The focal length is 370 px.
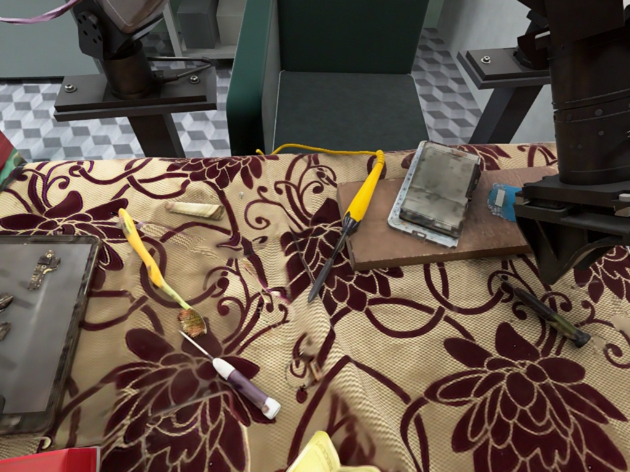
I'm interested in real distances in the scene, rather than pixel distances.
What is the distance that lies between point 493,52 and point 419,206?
38.7cm

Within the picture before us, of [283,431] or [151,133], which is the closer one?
[283,431]

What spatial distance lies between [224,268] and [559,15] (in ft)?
1.167

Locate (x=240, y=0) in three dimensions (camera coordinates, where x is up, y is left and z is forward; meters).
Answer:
(1.066, 0.339, 1.689)

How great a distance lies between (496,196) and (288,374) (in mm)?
325

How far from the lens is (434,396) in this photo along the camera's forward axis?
34.6 cm

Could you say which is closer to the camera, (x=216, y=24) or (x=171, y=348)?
(x=171, y=348)

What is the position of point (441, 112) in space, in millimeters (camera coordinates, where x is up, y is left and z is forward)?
(547, -558, 1646)

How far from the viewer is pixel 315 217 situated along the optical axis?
0.460 meters

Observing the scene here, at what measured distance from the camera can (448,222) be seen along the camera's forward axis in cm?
41.8

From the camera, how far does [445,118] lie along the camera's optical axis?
5.313ft

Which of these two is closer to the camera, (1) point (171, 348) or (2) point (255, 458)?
(2) point (255, 458)

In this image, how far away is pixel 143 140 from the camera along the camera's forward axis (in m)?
0.611

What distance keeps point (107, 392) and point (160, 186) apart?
25.1 cm

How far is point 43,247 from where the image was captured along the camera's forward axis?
409 millimetres

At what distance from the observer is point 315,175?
493 millimetres

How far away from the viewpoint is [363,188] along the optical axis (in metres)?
0.440
